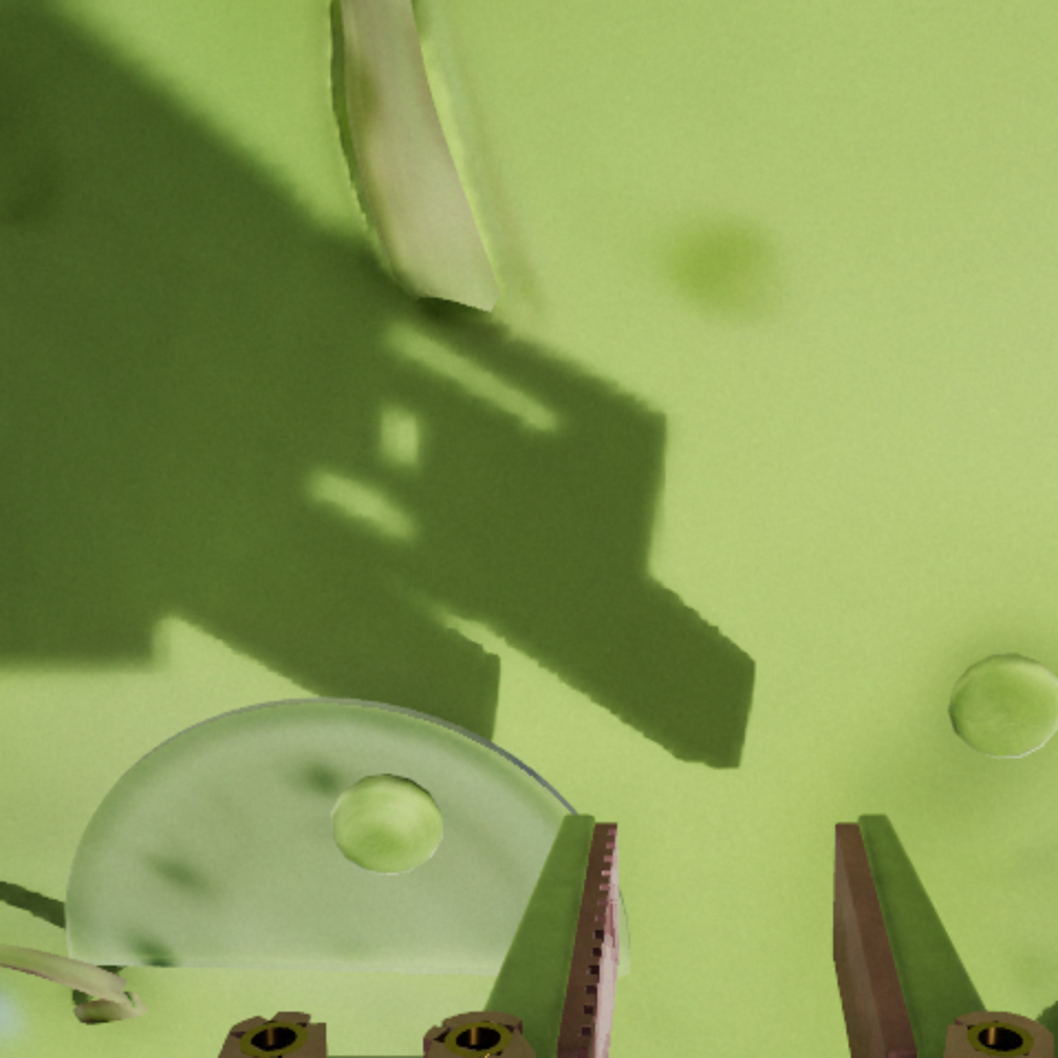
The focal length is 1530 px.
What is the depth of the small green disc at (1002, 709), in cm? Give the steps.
True size ≈ 1.6 cm
Opposite edges: (967, 745), (1044, 668)
Apparent size = √((1044 - 967)² + (745 - 668)²) = 109 px
Distance from the camera = focal length · true size / apparent size = 1530 · 1.6 / 109 = 22.5 cm
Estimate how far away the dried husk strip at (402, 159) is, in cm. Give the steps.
True size ≈ 1.1 cm
Opposite edges: (359, 173), (447, 146)
Apparent size = √((447 - 359)² + (173 - 146)²) = 92 px
Distance from the camera = focal length · true size / apparent size = 1530 · 1.1 / 92 = 18.3 cm
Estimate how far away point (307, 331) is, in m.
0.205
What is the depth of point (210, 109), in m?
0.193
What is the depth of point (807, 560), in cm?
21.9
